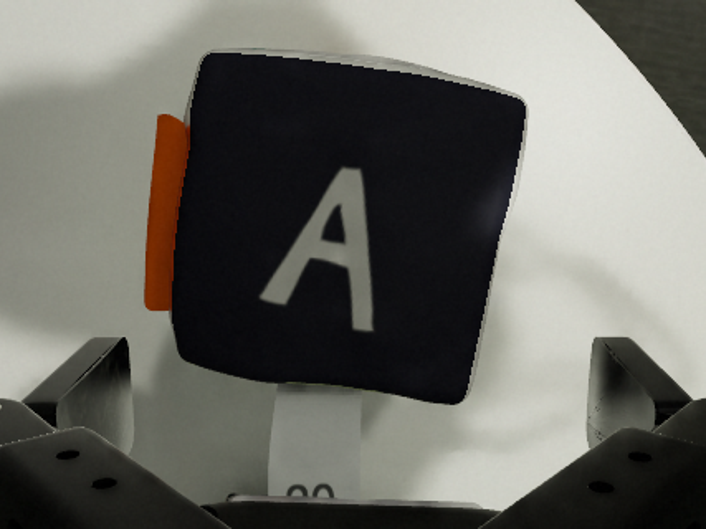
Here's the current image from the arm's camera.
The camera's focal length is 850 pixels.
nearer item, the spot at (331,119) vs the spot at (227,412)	the spot at (331,119)
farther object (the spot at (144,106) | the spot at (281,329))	the spot at (144,106)
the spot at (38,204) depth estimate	0.36 metres
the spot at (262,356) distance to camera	0.20 metres
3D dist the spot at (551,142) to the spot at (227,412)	0.18 metres
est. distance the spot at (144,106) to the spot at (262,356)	0.18 metres
